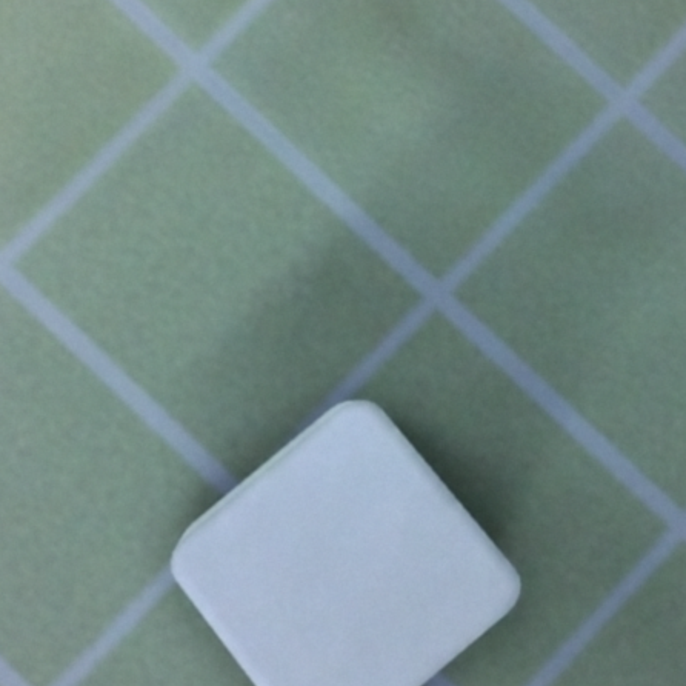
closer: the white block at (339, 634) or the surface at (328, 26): The white block at (339, 634)
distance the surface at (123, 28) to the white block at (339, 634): 9cm
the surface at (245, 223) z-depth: 26cm
